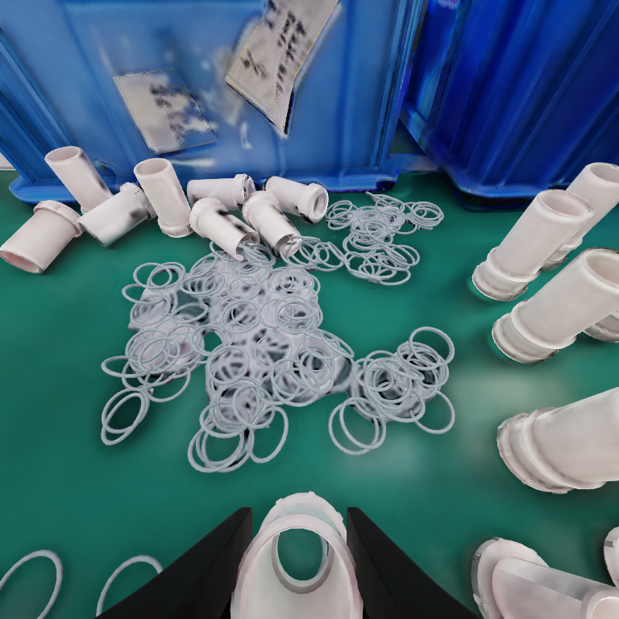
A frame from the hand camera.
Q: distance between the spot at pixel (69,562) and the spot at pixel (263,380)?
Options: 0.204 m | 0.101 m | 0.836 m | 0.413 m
0.101 m
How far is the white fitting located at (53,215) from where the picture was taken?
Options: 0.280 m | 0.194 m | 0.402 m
0.194 m
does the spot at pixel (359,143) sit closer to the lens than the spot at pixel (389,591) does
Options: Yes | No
No
